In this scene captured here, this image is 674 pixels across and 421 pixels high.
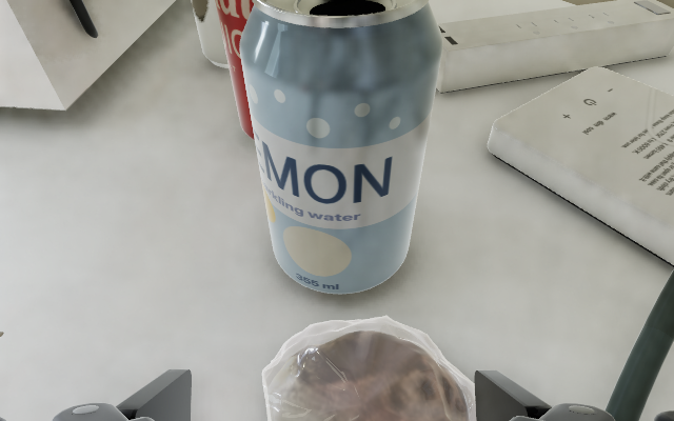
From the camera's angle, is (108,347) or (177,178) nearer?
(108,347)

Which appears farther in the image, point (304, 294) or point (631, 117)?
point (631, 117)

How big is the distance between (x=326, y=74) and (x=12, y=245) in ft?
0.654

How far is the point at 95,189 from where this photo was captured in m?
0.251

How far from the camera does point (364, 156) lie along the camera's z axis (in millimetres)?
137

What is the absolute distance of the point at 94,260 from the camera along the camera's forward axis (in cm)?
21.5

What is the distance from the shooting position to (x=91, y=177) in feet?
0.848

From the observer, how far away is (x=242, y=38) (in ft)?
0.449

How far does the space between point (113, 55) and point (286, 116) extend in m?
0.254

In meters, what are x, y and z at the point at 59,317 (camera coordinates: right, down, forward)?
(-0.122, 0.047, 0.193)

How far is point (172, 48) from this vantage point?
0.374m

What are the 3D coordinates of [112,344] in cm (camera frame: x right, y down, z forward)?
(-9.4, 5.6, 18.4)

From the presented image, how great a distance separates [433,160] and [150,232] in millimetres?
165

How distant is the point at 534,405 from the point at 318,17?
4.18 inches

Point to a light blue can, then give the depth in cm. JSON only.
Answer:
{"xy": [332, 73], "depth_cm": 11.9}

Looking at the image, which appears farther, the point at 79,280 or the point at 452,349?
the point at 79,280

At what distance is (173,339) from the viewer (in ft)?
0.607

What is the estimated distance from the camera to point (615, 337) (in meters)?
0.183
